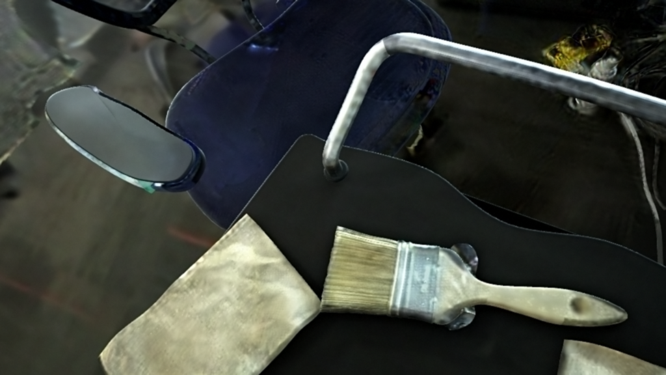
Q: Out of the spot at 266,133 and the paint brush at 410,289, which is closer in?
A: The paint brush at 410,289
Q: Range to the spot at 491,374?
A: About 29.0 centimeters
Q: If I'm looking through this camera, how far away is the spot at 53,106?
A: About 55.3 centimeters
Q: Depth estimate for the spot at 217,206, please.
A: About 59.7 centimeters
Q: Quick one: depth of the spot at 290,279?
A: About 33.3 centimeters
